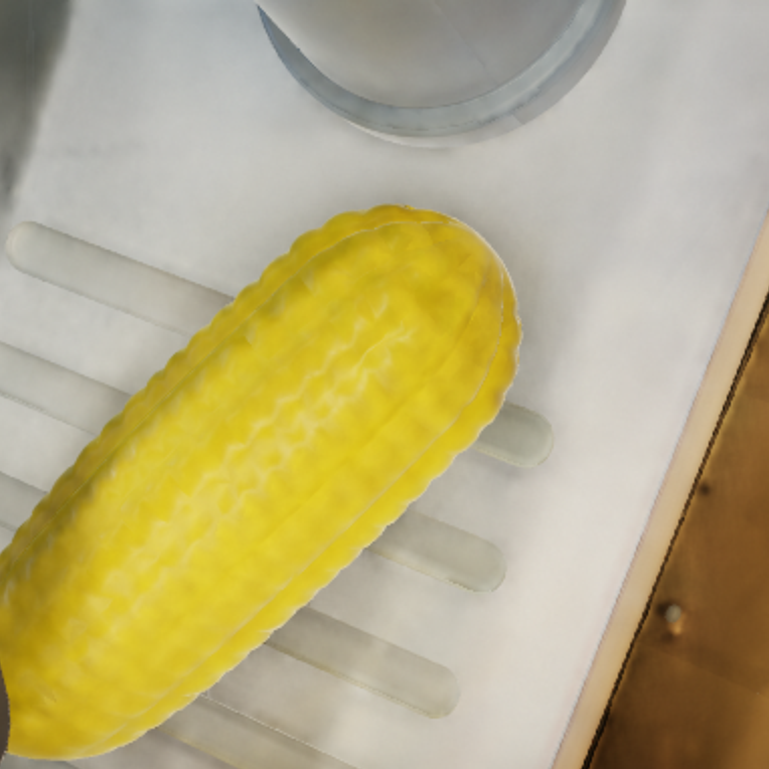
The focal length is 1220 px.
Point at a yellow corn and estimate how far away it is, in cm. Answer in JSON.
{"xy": [300, 395], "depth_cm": 13.5}
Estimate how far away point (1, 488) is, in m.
0.182
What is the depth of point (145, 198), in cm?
17.2
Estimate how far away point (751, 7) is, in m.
0.150
